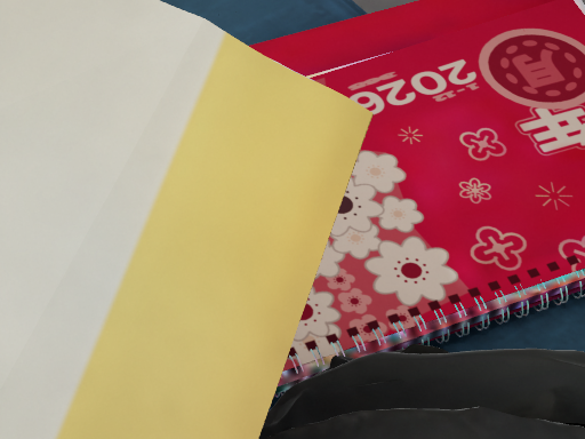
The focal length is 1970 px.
[request] I want the depth gap: how far behind the surface at (263, 170) is the surface at (503, 60) in inches?
[reply] Roughly 12.0 inches.
[request] Depth to the surface at (206, 128), please. Report lengths in inches.
[reply] Roughly 20.9 inches.
[request] Tell me the distance from the viewpoint to the surface at (529, 32). Report lengths in inches.
[reply] Roughly 33.4 inches.
[request] the depth at the surface at (104, 293) in inches?
[reply] Roughly 19.8 inches.
[request] In this picture, how far from the camera is the surface at (111, 55) in inches?
[reply] Roughly 20.7 inches.
[request] Could you tell me how far apart the surface at (206, 128) and the surface at (263, 170) really are in inches?
[reply] Roughly 0.8 inches.
